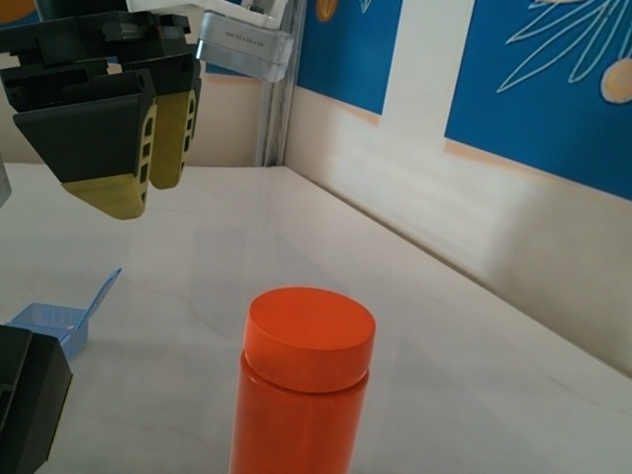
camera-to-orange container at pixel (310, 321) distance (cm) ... 21.3
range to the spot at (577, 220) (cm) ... 48.3
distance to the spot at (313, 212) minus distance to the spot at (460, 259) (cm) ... 11.2
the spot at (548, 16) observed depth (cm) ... 49.8
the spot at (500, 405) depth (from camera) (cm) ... 37.3
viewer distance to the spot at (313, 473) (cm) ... 21.4
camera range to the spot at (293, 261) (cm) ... 55.8
